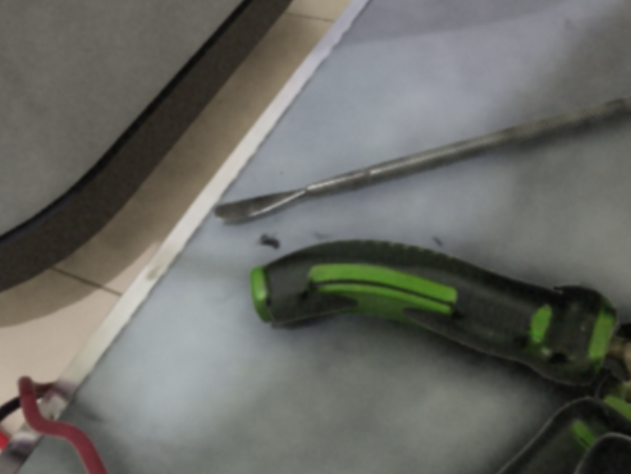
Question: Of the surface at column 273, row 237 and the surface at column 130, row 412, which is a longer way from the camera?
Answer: Between the surface at column 273, row 237 and the surface at column 130, row 412, the more distant from the lens is the surface at column 273, row 237.

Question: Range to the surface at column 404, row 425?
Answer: From the look of it, the surface at column 404, row 425 is 4.4 inches from the camera.

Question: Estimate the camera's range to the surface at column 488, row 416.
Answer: From the look of it, the surface at column 488, row 416 is 4.3 inches from the camera.

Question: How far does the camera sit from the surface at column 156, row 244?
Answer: In camera coordinates, the surface at column 156, row 244 has a depth of 19.7 inches.

